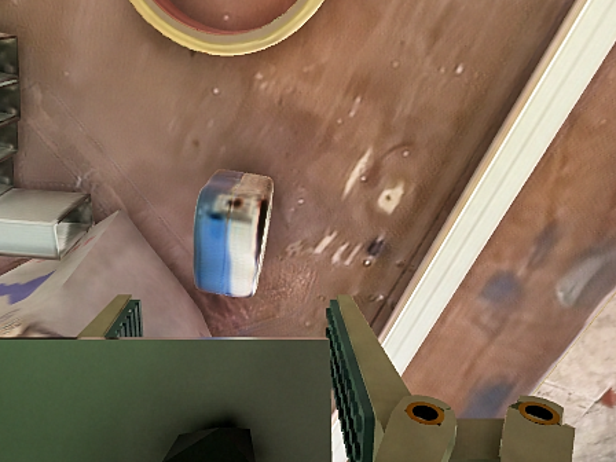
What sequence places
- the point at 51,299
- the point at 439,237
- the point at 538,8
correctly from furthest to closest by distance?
1. the point at 439,237
2. the point at 538,8
3. the point at 51,299

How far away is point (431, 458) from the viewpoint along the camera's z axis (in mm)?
72

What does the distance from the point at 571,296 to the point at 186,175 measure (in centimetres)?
21.4

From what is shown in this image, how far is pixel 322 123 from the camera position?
0.23 meters

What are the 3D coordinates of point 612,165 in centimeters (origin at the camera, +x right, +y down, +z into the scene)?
(14.3, -3.1, 24.4)

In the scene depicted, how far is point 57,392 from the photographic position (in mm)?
23

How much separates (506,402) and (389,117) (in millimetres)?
190

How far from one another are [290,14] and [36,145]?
0.477 feet

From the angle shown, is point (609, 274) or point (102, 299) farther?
point (609, 274)

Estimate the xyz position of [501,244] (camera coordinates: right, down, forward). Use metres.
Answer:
(0.099, 0.007, 0.262)

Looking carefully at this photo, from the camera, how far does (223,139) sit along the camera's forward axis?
0.782 ft

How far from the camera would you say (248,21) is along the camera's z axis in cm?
21.5

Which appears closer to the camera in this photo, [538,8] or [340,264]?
[538,8]

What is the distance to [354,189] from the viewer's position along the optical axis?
9.81 inches

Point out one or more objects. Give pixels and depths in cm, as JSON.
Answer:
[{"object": "small blue-white block", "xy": [228, 200], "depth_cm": 19.1}, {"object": "masking tape roll", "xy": [183, 30], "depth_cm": 19.3}]

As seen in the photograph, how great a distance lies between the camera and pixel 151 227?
0.849ft

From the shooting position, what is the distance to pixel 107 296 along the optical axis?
0.682 ft

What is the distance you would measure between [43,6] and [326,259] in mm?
182
